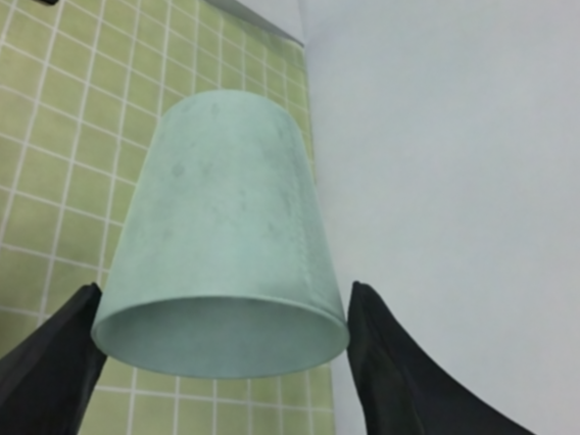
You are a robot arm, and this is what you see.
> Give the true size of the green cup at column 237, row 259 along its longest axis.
Roughly 10.0cm
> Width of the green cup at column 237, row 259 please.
Roughly 6.3cm
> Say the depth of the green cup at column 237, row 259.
Roughly 11.4cm
